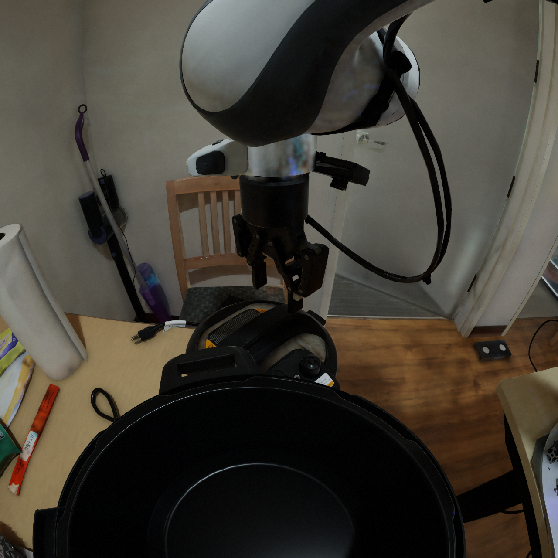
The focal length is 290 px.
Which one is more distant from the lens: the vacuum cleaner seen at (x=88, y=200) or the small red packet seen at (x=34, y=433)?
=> The vacuum cleaner
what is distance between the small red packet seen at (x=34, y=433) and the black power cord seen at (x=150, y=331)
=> Around 30.6 cm
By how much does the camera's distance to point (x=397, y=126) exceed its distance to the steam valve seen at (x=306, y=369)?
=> Around 81.7 cm
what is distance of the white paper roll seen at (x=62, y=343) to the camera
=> Around 39.6 cm
